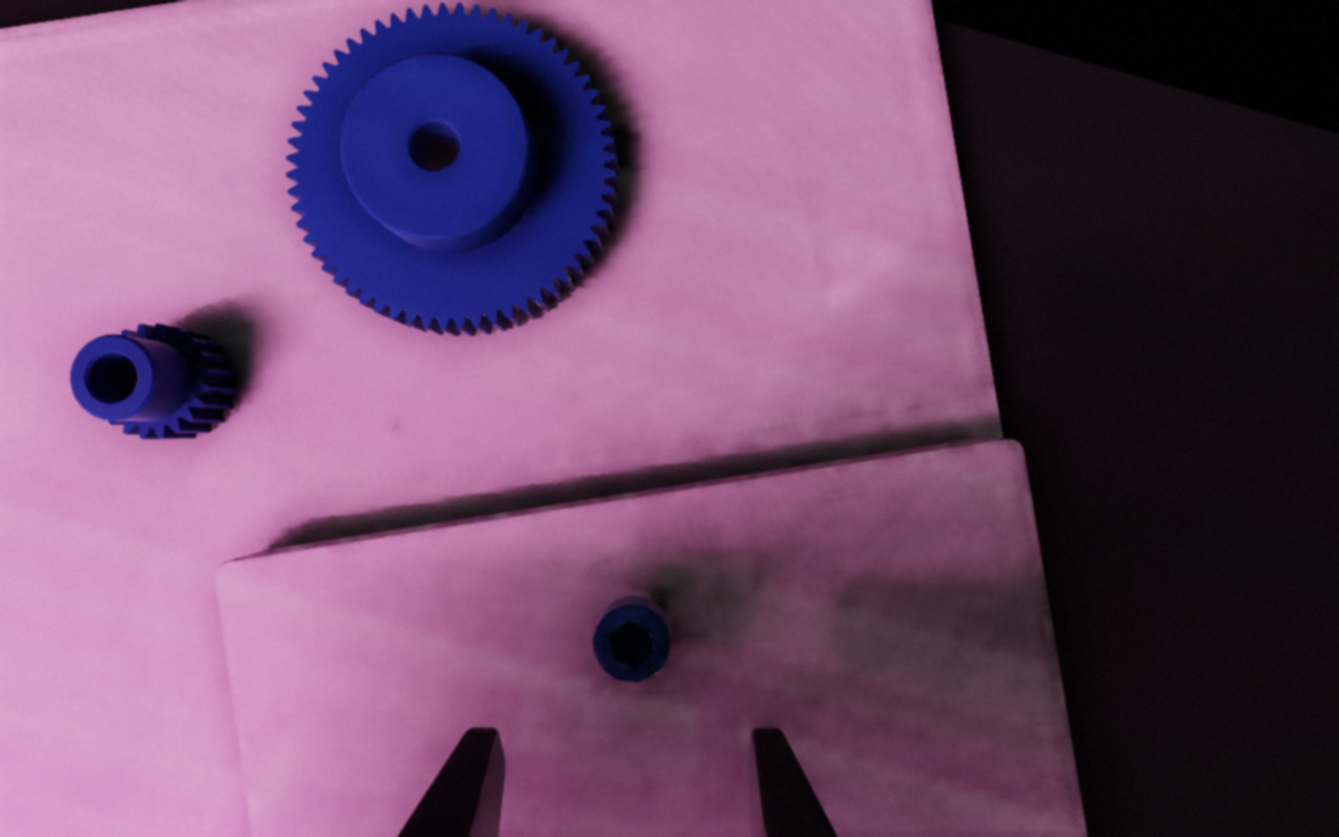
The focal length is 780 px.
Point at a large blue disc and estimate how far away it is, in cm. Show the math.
Position in the image: (502, 199)
Edges: (294, 169), (618, 169)
Size in pixels = 618 - 294 = 324 px
True size ≈ 6.1 cm
Depth = focal length * true size / size in pixels = 780 * 6.1 / 324 = 14.7 cm
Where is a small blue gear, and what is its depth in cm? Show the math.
Position in the image: (186, 370)
Edges: (154, 325), (154, 439)
Size in pixels = 439 - 325 = 114 px
True size ≈ 2.1 cm
Depth = focal length * true size / size in pixels = 780 * 2.1 / 114 = 14.4 cm
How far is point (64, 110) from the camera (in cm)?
15.7
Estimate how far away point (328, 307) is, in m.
0.156
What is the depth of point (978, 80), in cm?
16.4
